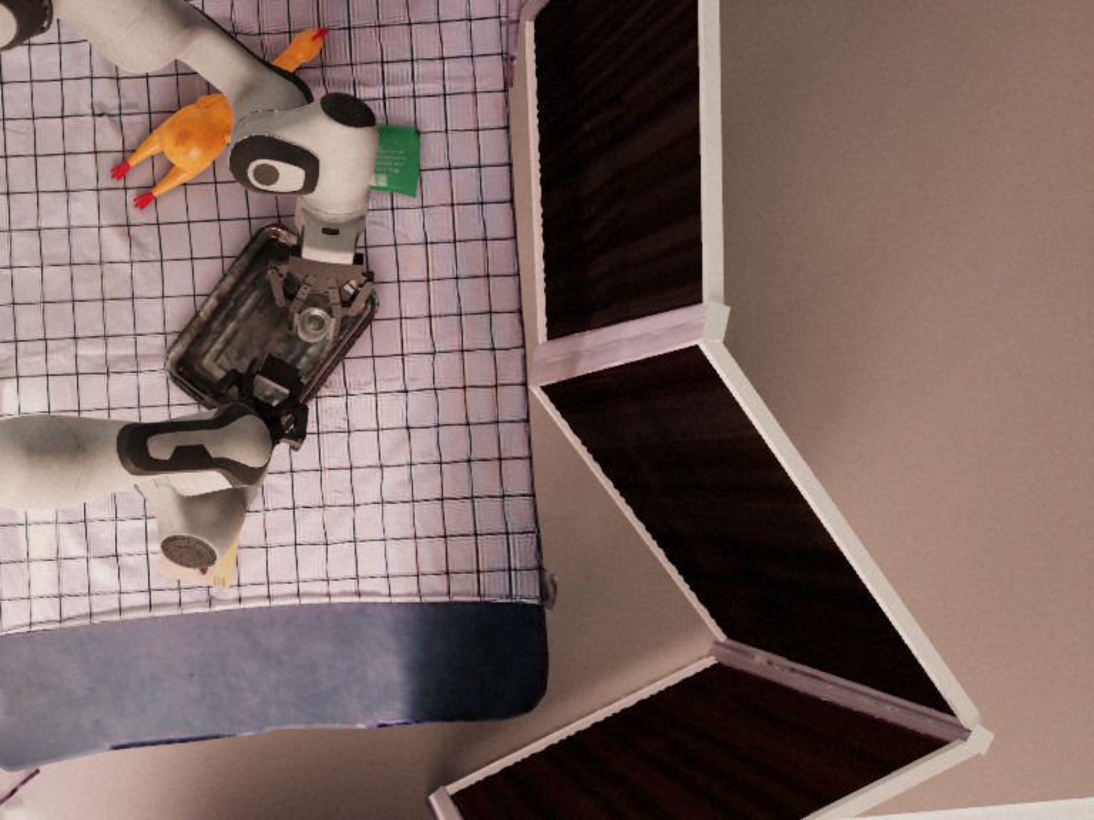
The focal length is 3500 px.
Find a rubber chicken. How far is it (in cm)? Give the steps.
Pixel: (190, 125)
Endpoints: (159, 126), (197, 174)
Size in the image = √((197 − 159)² + (174 − 126)²) = 61 px
True size ≈ 7.9 cm
Distance = focal length × true size / size in the image = 3500 × 7.9 / 61 = 453.3 cm
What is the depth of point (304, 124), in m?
4.213
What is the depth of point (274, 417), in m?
4.361
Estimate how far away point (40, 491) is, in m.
3.919
